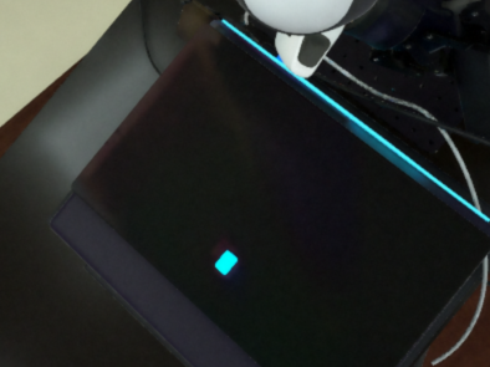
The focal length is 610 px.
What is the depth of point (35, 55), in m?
1.818
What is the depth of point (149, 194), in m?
0.649
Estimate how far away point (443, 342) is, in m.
1.469
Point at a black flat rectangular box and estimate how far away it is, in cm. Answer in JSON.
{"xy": [190, 224], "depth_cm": 63.4}
